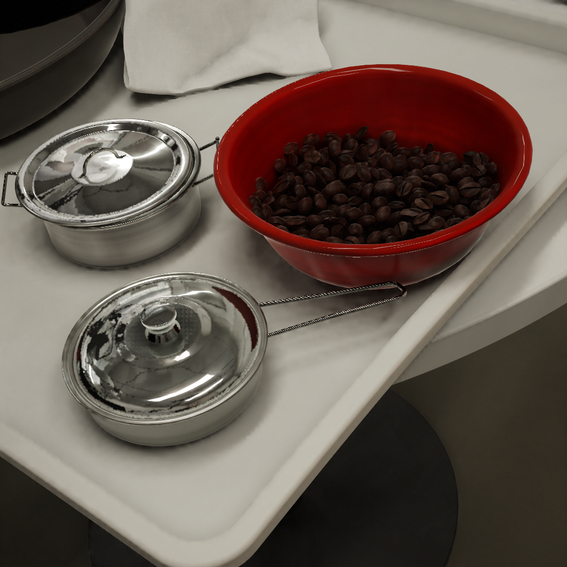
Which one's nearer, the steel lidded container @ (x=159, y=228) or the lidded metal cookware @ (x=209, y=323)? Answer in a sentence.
The lidded metal cookware is closest.

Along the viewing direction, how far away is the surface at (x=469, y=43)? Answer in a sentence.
Its depth is about 27.1 in.

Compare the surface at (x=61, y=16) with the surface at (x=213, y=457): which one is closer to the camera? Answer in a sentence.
The surface at (x=61, y=16) is closer.

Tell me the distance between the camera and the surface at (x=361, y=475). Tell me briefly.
51.5 in or so.

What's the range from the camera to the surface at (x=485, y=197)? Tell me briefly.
About 20.3 in.

